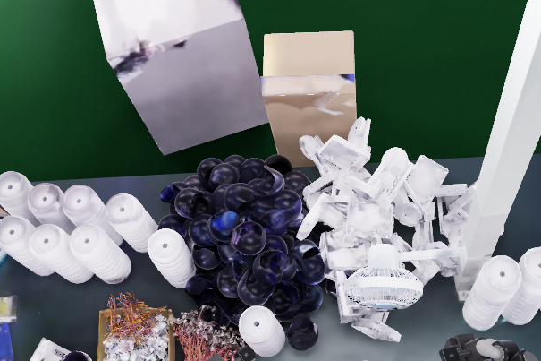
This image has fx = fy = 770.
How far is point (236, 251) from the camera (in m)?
2.371
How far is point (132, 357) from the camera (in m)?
2.296
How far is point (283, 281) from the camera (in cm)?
231.2
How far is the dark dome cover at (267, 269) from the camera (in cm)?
231.0
